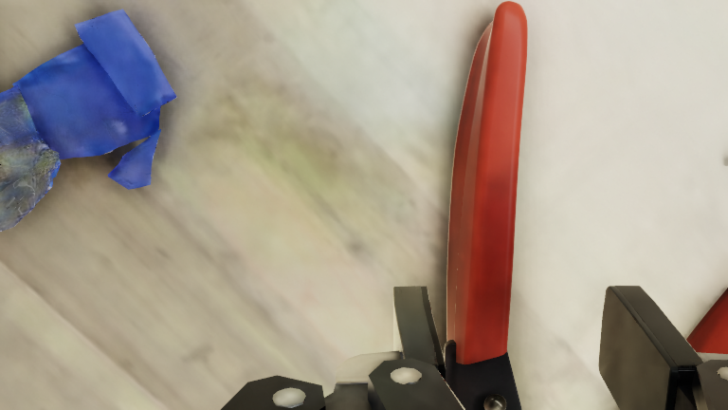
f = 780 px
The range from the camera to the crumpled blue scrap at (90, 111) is 18.5 centimetres.
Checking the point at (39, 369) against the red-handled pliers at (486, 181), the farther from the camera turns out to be the point at (39, 369).
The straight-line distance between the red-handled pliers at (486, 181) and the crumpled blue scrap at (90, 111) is 9.5 centimetres.
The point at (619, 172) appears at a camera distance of 19.9 centimetres.
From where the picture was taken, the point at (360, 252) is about 20.4 centimetres away.
